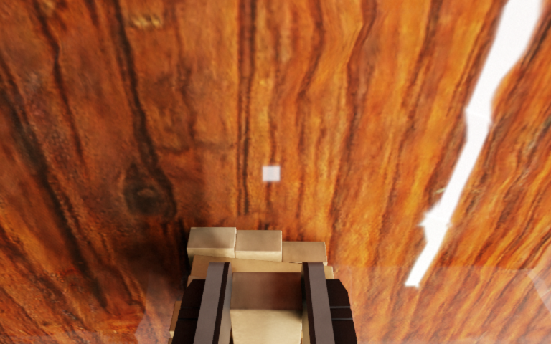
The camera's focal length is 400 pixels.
In the direction the gripper is pointing, how far off is the light tan blocks near x=270, y=246 in metres?
0.064 meters

For this frame, decide whether the end effector is aligned with the light tan blocks near x=270, y=246 to within 0.03 meters.
no

